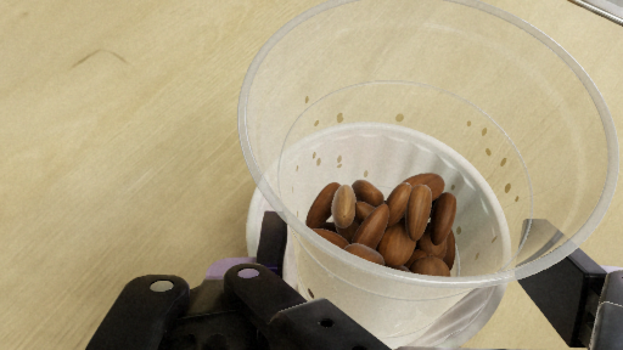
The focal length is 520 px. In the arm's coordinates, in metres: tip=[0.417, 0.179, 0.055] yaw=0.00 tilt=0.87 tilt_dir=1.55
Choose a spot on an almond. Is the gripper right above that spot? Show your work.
Almond: at (405, 199)
Spot straight below the gripper: (383, 263)
Offset right in the image ≈ 0.007 m
Offset up in the image ≈ 0.019 m
Image right, in the arm's axes = (cos(yaw), sin(yaw)) = (cos(0.00), sin(0.00)) = (1.000, 0.000)
Image up, in the arm's axes = (-sin(yaw), cos(yaw)) = (0.000, 1.000)
Move = offset right · image right + offset up · image up = 0.007 · (1.000, 0.000) + 0.019 · (0.000, 1.000) = (0.007, 0.019) m
Target = tip + move = (0.417, 0.179) + (0.007, 0.019) = (0.424, 0.198) m
Distance to move = √(0.007² + 0.019²) = 0.02025 m
Lined up (within 0.02 m)? 0.02025 ≥ 0.02, so no
